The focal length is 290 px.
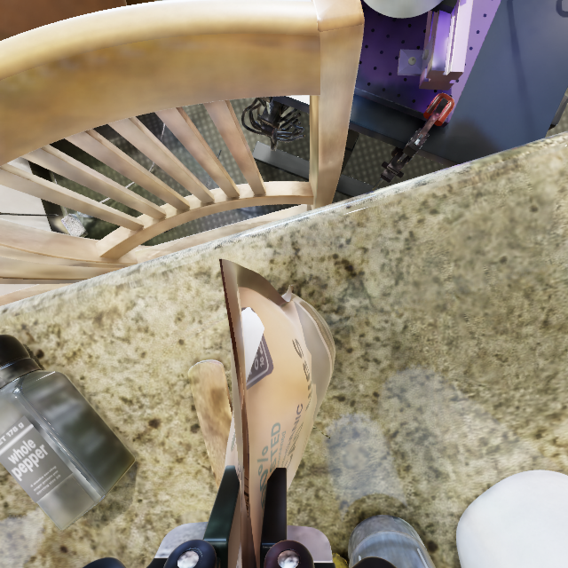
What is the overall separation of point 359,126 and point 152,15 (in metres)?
0.366

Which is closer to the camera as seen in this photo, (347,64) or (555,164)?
(347,64)

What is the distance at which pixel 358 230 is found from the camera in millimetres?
266

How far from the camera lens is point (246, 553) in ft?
0.236

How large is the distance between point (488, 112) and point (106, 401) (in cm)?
66.5

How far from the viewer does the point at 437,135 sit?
473 mm

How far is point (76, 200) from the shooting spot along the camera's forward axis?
37.4 cm

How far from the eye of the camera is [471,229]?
26.0cm

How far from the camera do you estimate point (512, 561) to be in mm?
222

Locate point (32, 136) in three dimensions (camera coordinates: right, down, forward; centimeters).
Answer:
(-22.1, -13.0, 25.5)

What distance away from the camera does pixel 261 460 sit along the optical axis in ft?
0.314

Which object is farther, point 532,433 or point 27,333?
point 27,333

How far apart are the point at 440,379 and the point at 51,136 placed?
1.373ft

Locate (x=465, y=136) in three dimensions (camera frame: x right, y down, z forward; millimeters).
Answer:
(294, -239, 471)

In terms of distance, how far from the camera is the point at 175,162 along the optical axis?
363 millimetres

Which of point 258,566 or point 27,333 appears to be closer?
point 258,566

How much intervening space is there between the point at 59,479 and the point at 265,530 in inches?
10.23
